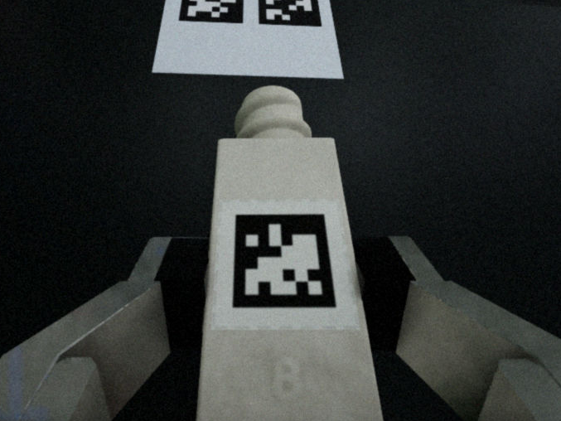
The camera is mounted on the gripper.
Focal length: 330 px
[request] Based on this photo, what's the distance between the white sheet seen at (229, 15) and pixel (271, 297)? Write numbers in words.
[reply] Two hundred forty millimetres.
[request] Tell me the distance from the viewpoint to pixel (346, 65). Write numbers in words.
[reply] Two hundred thirty-one millimetres.
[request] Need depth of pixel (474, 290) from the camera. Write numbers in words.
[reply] One hundred eighty-one millimetres.
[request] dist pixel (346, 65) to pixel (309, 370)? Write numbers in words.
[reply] Two hundred eighteen millimetres.
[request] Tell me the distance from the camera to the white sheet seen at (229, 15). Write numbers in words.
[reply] Two hundred thirty-six millimetres.
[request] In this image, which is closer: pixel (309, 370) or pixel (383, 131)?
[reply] Pixel (309, 370).
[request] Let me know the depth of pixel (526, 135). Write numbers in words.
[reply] Two hundred twenty-five millimetres.
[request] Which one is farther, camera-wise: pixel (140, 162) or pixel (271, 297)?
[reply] Pixel (140, 162).
